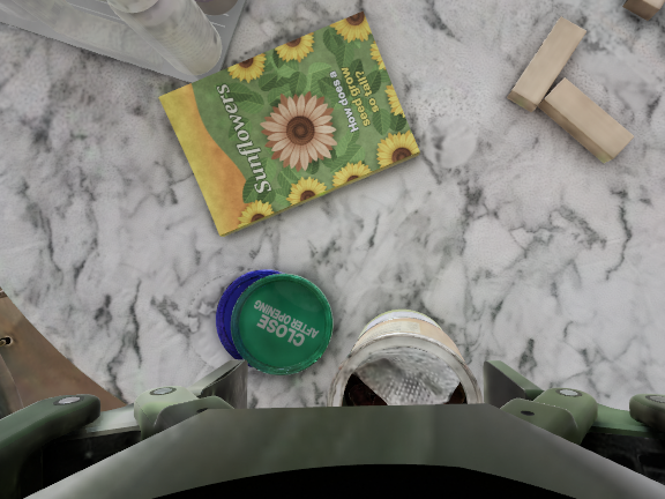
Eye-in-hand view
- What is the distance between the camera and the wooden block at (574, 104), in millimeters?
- 297 mm
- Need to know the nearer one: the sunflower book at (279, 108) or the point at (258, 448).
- the point at (258, 448)
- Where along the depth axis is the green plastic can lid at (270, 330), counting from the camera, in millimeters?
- 332 mm
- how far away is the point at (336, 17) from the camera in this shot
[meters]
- 0.348 m
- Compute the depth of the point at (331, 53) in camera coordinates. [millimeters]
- 326 mm
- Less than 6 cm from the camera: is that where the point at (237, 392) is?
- no
